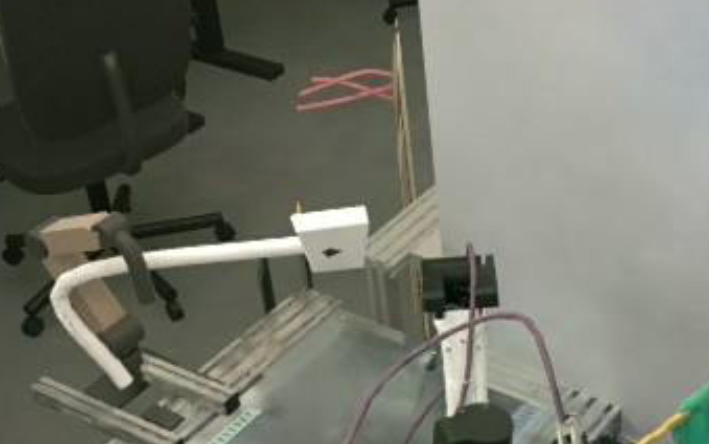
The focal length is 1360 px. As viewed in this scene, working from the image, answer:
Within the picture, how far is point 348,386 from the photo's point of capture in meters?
2.119

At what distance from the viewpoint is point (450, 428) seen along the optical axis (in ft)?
4.084

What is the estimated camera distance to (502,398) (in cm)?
205.2

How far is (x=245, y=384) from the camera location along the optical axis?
214.9 centimetres

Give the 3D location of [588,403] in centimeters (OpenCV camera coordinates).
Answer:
(35.2, 27.3, 203.4)

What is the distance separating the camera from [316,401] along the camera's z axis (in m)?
2.099

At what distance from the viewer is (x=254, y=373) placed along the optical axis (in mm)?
2166

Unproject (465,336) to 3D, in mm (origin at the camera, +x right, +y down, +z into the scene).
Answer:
(130, 134, 1603)

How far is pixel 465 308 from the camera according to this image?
1.617 m

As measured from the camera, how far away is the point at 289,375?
7.079 feet

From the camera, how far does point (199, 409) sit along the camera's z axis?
211.0 centimetres

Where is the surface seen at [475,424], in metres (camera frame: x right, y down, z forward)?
(0.111, 0.186, 1.251)
